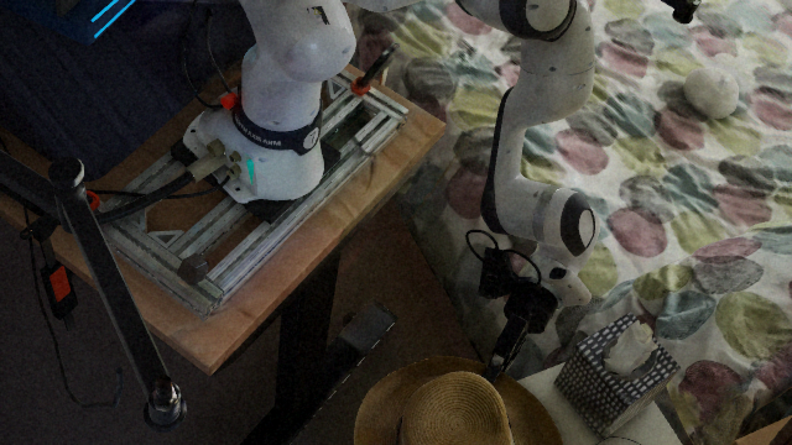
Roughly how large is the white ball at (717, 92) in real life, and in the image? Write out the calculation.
Physical span: about 12.4 cm
Endpoints: (684, 92), (738, 92)
Span in the image = 738 - 684 = 54 px
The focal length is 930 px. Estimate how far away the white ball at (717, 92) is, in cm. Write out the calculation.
Depth = focal length * physical span / span in the image = 930 * 12.4 / 54 = 213.6 cm
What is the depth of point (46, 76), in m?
1.410
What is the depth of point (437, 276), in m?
2.141
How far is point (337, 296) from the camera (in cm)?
230.2
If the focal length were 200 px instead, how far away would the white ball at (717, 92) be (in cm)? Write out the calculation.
Depth = focal length * physical span / span in the image = 200 * 12.4 / 54 = 45.9 cm
